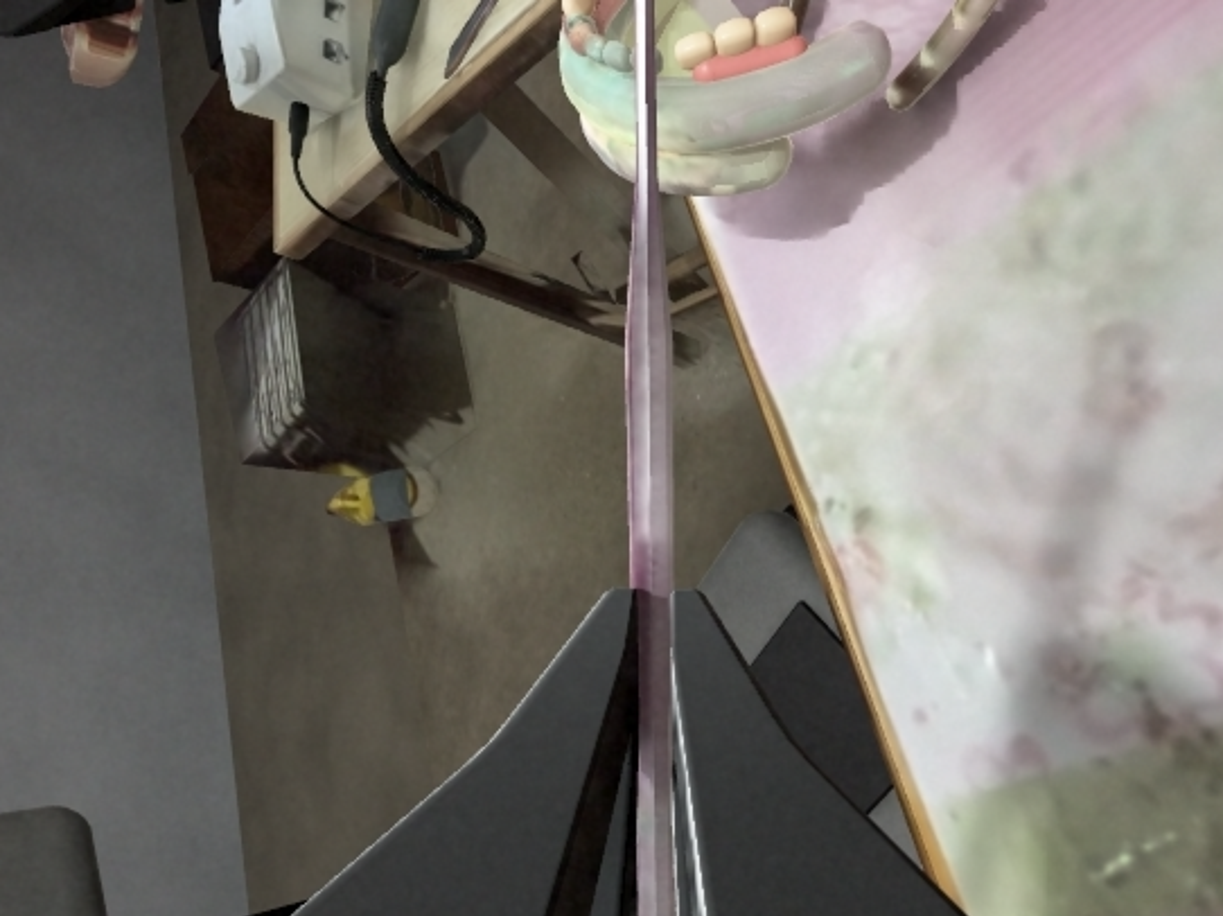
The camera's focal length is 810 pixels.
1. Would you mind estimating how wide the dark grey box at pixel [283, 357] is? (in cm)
About 47 centimetres
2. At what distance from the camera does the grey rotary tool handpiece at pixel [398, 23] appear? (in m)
About 0.63 metres
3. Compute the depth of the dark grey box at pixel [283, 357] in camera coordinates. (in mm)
About 1473 millimetres
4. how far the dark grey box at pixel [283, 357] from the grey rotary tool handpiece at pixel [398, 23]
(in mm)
About 980 millimetres
